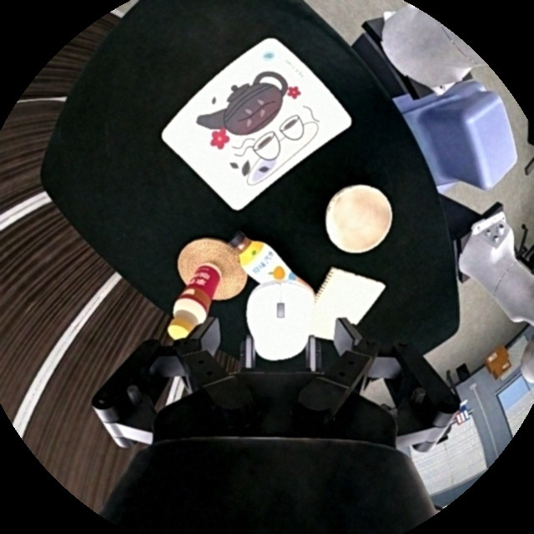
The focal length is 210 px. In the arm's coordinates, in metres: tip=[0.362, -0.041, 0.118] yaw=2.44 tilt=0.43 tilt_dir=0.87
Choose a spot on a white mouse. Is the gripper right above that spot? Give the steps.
White mouse: at (289, 332)
Where the gripper would land: (277, 306)
Error right in the picture ≈ 0.011 m
Error up in the picture ≈ -0.027 m
Picture right, in the arm's axes = (cos(yaw), sin(yaw)) = (cos(2.44), sin(2.44)) = (-0.764, 0.645)
Picture up, in the arm's axes = (-sin(yaw), cos(yaw)) = (-0.645, -0.764)
Move = error right × picture right + error up × picture up = 0.011 × (-0.764, 0.645) + (-0.027) × (-0.645, -0.764) = (0.009, 0.028) m
Goal = tip + move = (0.362, -0.041) + (0.009, 0.028) = (0.371, -0.013) m
Distance to move = √(0.009² + 0.028²) = 0.029 m
Lined up (within 0.02 m)? 0.029 ≥ 0.02, so no
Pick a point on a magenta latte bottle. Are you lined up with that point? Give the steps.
Magenta latte bottle: at (197, 310)
Where the gripper would land: (277, 306)
Error right in the picture ≈ -0.125 m
Error up in the picture ≈ -0.100 m
Picture right, in the arm's axes = (cos(yaw), sin(yaw)) = (cos(2.44), sin(2.44)) = (-0.764, 0.645)
Picture up, in the arm's axes = (-sin(yaw), cos(yaw)) = (-0.645, -0.764)
Move = error right × picture right + error up × picture up = -0.125 × (-0.764, 0.645) + (-0.100) × (-0.645, -0.764) = (0.160, -0.004) m
Goal = tip + move = (0.362, -0.041) + (0.160, -0.004) = (0.522, -0.045) m
Distance to move = √(0.160² + (-0.004)²) = 0.160 m
Lined up (within 0.02 m)? 0.160 ≥ 0.02, so no
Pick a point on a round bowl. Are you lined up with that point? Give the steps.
Round bowl: at (351, 212)
Where the gripper would land: (277, 306)
Error right in the picture ≈ 0.138 m
Error up in the picture ≈ 0.009 m
Picture right, in the arm's axes = (cos(yaw), sin(yaw)) = (cos(2.44), sin(2.44)) = (-0.764, 0.645)
Picture up, in the arm's axes = (-sin(yaw), cos(yaw)) = (-0.645, -0.764)
Move = error right × picture right + error up × picture up = 0.138 × (-0.764, 0.645) + 0.009 × (-0.645, -0.764) = (-0.111, 0.082) m
Goal = tip + move = (0.362, -0.041) + (-0.111, 0.082) = (0.251, 0.041) m
Distance to move = √((-0.111)² + 0.082²) = 0.138 m
Lined up (within 0.02 m)? 0.138 ≥ 0.02, so no
